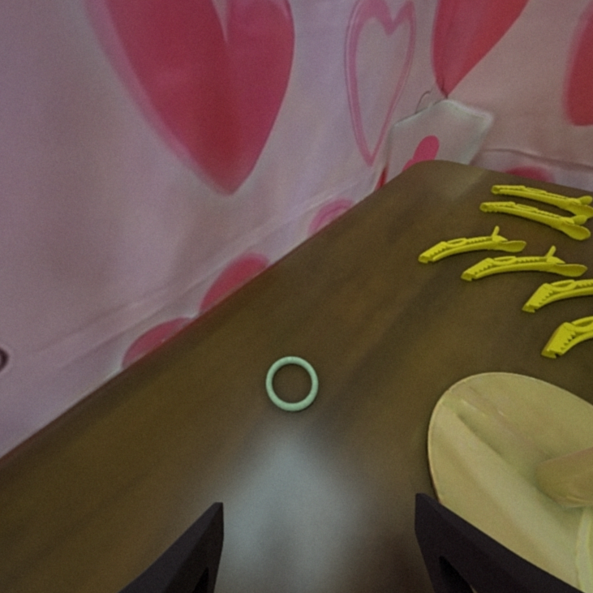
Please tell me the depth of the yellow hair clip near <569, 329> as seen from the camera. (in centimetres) About 21.5 centimetres.
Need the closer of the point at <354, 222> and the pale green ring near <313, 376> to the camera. Going with the pale green ring near <313, 376>.
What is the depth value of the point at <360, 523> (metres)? About 0.153 metres.
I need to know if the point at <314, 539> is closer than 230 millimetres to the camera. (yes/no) Yes.
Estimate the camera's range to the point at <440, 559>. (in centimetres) Around 7.1 centimetres.
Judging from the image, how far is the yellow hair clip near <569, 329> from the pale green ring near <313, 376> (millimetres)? Straight line: 215 millimetres.
